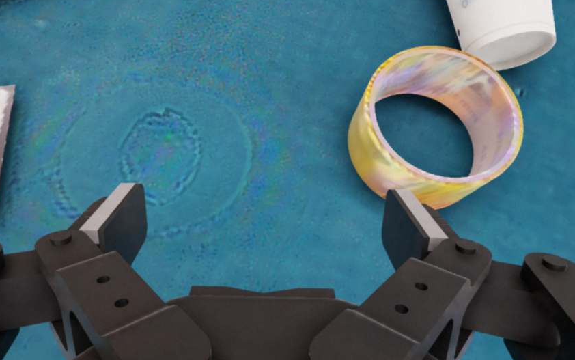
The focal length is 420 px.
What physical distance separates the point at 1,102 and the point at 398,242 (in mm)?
260

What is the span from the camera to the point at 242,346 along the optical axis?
0.244ft

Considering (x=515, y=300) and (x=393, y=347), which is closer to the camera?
(x=393, y=347)

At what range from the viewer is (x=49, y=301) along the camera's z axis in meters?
0.101

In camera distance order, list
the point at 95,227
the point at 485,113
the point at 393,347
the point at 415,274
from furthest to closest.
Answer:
the point at 485,113
the point at 95,227
the point at 415,274
the point at 393,347

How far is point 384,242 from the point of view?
0.151 m

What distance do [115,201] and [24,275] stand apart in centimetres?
3.6

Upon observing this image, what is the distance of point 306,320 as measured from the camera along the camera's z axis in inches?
3.21

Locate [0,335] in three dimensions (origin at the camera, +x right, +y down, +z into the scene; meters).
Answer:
(-0.069, 0.037, 0.099)

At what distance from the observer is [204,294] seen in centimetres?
8.9

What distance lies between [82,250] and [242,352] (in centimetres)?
5.0

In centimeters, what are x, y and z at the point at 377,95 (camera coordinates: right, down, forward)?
(6.0, -5.6, 28.1)

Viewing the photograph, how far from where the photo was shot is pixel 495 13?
26.5 cm

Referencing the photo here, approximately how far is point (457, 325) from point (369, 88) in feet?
0.571

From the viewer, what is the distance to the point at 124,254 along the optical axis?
0.128m

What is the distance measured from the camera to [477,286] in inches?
3.87

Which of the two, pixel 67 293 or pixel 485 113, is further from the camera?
pixel 485 113

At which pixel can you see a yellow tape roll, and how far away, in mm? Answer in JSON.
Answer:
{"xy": [494, 140], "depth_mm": 262}
